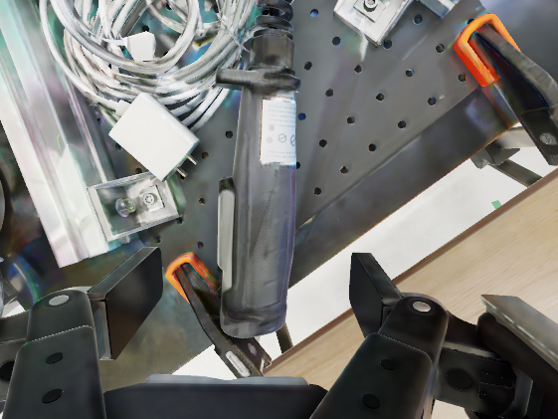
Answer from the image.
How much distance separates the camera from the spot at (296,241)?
I'd say 249 mm.

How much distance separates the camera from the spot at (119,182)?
I'd say 213 mm.

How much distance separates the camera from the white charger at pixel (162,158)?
I'd say 208 mm.

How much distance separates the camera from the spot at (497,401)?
I'd say 70 mm.

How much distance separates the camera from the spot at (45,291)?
I'd say 283 mm.

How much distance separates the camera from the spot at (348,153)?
I'd say 222 mm.

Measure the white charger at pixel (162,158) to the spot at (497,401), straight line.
~204 mm

